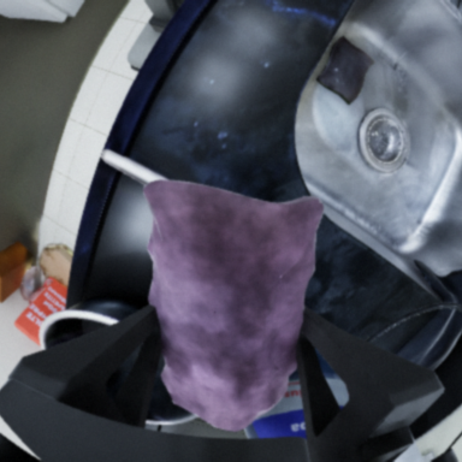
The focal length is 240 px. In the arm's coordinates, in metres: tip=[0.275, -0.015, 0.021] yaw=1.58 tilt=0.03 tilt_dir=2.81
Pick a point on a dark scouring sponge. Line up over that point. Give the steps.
Dark scouring sponge: at (337, 71)
Where the gripper would land: (231, 243)
Offset right in the picture ~ 0.161 m
Offset up in the picture ~ 0.215 m
Picture right, in the arm's axes = (cos(yaw), sin(yaw)) = (cos(1.58), sin(1.58)) = (-0.009, 1.000)
Picture up, in the arm's axes = (-sin(yaw), cos(yaw)) = (-1.000, -0.009)
Move = offset right * picture right + offset up * picture up = 0.161 * (-0.009, 1.000) + 0.215 * (-1.000, -0.009) = (-0.216, 0.159) m
Target = tip + move = (0.275, -0.015) + (-0.216, 0.159) = (0.059, 0.144) m
Distance to move = sqrt((-0.216)**2 + 0.159**2) = 0.268 m
Already lined up (within 0.02 m)? 0.268 >= 0.02, so no
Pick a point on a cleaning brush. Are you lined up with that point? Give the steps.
Cleaning brush: at (122, 164)
Where the gripper would land: (231, 243)
Offset right in the picture ~ -0.083 m
Offset up in the picture ~ 0.066 m
Picture right, in the arm's axes = (cos(yaw), sin(yaw)) = (cos(1.58), sin(1.58)) = (-0.009, 1.000)
Picture up, in the arm's axes = (-sin(yaw), cos(yaw)) = (-1.000, -0.009)
Move = offset right * picture right + offset up * picture up = -0.083 * (-0.009, 1.000) + 0.066 * (-1.000, -0.009) = (-0.065, -0.084) m
Target = tip + move = (0.275, -0.015) + (-0.065, -0.084) = (0.210, -0.099) m
Distance to move = sqrt((-0.065)**2 + (-0.084)**2) = 0.106 m
Lined up (within 0.02 m)? 0.106 >= 0.02, so no
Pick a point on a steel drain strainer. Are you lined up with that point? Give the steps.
Steel drain strainer: at (381, 144)
Where the gripper would land: (231, 243)
Offset right in the picture ~ 0.274 m
Offset up in the picture ~ 0.107 m
Picture right, in the arm's axes = (cos(yaw), sin(yaw)) = (cos(1.58), sin(1.58)) = (-0.009, 1.000)
Picture up, in the arm's axes = (-sin(yaw), cos(yaw)) = (-1.000, -0.009)
Move = offset right * picture right + offset up * picture up = 0.274 * (-0.009, 1.000) + 0.107 * (-1.000, -0.009) = (-0.109, 0.273) m
Target = tip + move = (0.275, -0.015) + (-0.109, 0.273) = (0.166, 0.258) m
Distance to move = sqrt((-0.109)**2 + 0.273**2) = 0.294 m
Lined up (within 0.02 m)? 0.294 >= 0.02, so no
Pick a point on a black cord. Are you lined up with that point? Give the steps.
Black cord: at (436, 307)
Where the gripper would land: (231, 243)
Offset right in the picture ~ 0.188 m
Offset up in the picture ~ -0.036 m
Picture right, in the arm's axes = (cos(yaw), sin(yaw)) = (cos(1.58), sin(1.58)) = (-0.009, 1.000)
Picture up, in the arm's axes = (-sin(yaw), cos(yaw)) = (-1.000, -0.009)
Move = offset right * picture right + offset up * picture up = 0.188 * (-0.009, 1.000) + (-0.036) * (-1.000, -0.009) = (0.034, 0.188) m
Target = tip + move = (0.275, -0.015) + (0.034, 0.188) = (0.309, 0.173) m
Distance to move = sqrt(0.034**2 + 0.188**2) = 0.191 m
Lined up (within 0.02 m)? 0.191 >= 0.02, so no
